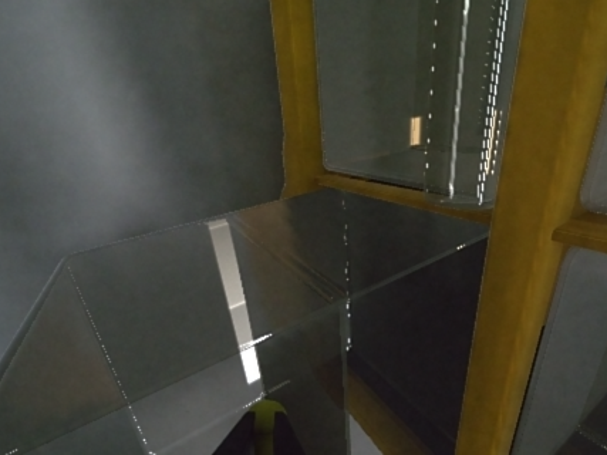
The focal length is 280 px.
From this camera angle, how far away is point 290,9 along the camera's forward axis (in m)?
0.12

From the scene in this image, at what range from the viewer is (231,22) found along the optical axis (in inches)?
4.99

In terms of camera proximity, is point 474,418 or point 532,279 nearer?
point 532,279

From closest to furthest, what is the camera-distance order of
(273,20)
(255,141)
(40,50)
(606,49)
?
(606,49), (40,50), (273,20), (255,141)

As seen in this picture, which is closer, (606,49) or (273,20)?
(606,49)

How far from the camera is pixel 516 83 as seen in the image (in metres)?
0.06

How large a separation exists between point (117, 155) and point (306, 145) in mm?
84

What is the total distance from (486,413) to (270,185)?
0.13 meters

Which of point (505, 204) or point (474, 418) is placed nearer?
point (505, 204)

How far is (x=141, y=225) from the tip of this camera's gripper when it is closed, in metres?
0.10

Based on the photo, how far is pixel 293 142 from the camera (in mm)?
137

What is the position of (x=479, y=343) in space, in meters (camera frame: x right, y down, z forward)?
(0.051, 0.034, 0.088)

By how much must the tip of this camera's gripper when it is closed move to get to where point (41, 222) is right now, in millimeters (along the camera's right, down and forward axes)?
(-95, -67, 18)

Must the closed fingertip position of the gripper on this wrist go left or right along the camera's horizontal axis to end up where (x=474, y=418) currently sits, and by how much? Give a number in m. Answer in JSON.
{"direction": "right", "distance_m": 0.067}

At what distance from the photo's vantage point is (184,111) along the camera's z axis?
12.6 centimetres

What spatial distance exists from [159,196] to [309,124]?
0.08 m

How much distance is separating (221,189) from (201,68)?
0.183 feet

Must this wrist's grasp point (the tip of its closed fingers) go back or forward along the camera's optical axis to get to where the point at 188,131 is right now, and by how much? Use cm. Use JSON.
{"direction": "forward", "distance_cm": 3.9}

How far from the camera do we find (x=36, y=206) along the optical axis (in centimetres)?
10.6

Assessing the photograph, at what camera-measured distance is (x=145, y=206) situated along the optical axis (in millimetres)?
128

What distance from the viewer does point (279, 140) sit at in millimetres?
155

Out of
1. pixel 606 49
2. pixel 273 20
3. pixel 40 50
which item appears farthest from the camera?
pixel 273 20

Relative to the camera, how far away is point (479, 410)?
0.10 m

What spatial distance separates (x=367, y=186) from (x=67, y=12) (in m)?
0.13

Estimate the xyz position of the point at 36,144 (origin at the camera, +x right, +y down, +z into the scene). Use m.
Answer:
(-0.104, -0.032, 0.101)

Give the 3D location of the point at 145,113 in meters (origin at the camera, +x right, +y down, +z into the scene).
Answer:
(-0.069, -0.050, 0.118)

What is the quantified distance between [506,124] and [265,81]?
0.11 metres
